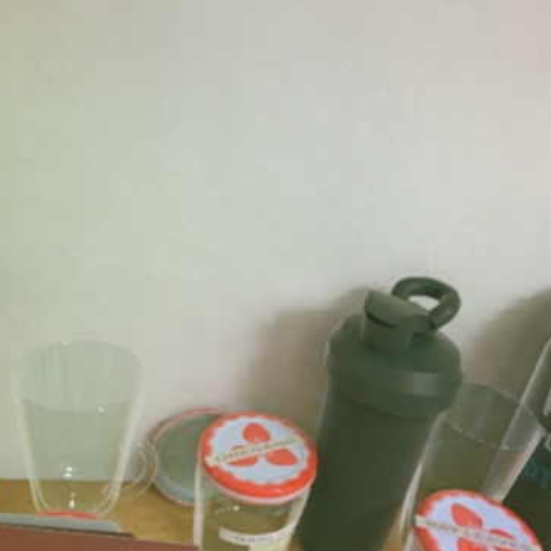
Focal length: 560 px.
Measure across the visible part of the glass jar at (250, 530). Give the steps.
Physical size ≈ 7.2 cm
Edges: (193, 519), (289, 539)
Apparent size = √((289 - 193)² + (539 - 519)²) = 98 px
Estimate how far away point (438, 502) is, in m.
0.374
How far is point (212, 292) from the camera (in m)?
0.397
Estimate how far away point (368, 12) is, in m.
0.332
